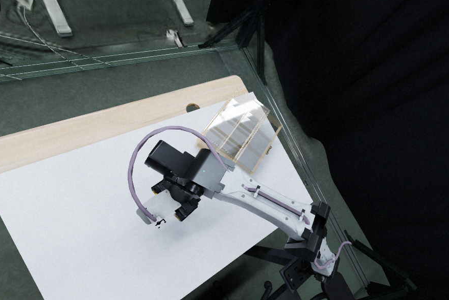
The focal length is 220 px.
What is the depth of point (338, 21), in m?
1.180
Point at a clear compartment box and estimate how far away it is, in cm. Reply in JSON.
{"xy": [244, 135], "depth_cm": 67.8}
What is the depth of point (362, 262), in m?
1.640
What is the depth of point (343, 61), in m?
1.201
